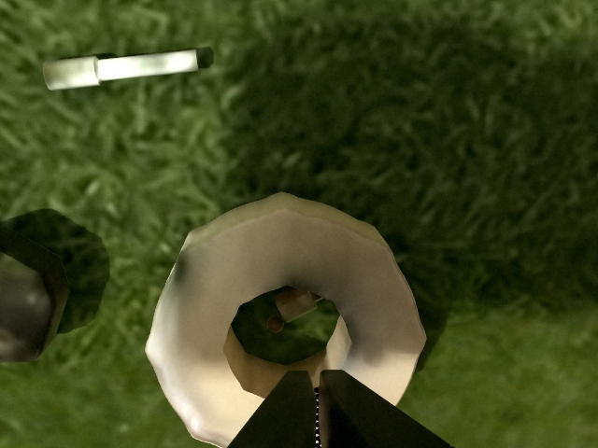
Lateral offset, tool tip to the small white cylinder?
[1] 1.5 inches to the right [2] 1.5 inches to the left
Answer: 2
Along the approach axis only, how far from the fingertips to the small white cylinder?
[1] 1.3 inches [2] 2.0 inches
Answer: 1
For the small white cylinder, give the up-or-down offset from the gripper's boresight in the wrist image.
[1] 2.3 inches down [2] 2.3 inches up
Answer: 2
